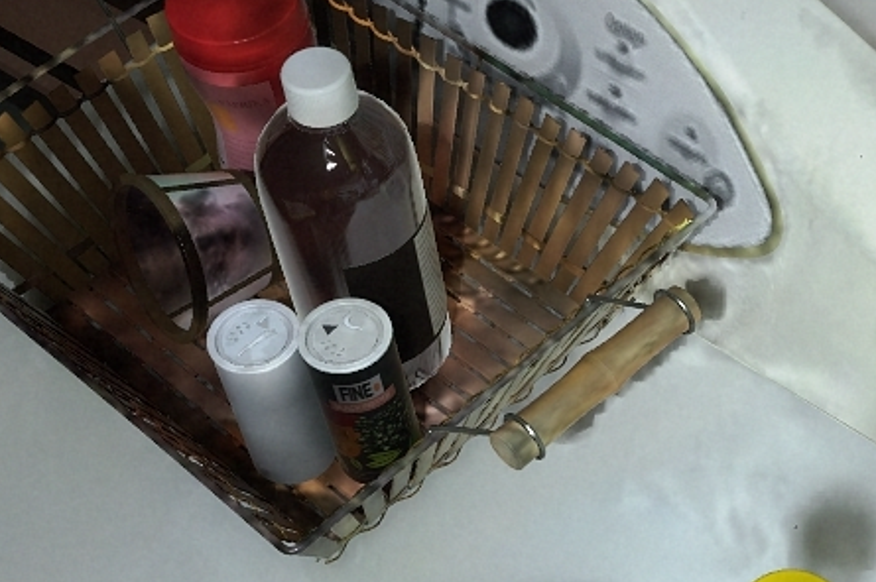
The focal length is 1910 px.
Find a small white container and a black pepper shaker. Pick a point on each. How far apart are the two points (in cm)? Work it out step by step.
Small white container: at (247, 337), depth ≈ 84.5 cm
Black pepper shaker: at (365, 368), depth ≈ 83.2 cm
Difference across the image ≈ 5.6 cm
Depth difference = 84.5 − 83.2 = 1.3 cm
Distance = √(difference across the image² + depth difference²) = √(5.6² + 1.3²) = 5.7 cm
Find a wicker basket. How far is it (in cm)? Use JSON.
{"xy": [219, 451], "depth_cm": 92.0}
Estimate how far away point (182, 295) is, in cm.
96.8
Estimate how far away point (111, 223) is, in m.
0.95
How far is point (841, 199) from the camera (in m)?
0.89
